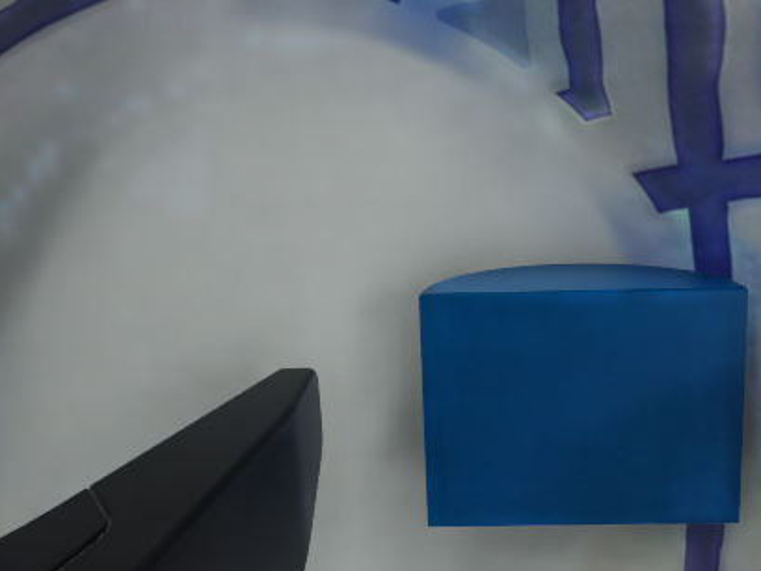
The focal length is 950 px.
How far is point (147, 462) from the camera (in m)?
0.08
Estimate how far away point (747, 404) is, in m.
0.12
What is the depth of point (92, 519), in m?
0.07
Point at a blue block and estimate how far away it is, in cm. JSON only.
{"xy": [667, 350], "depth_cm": 11.1}
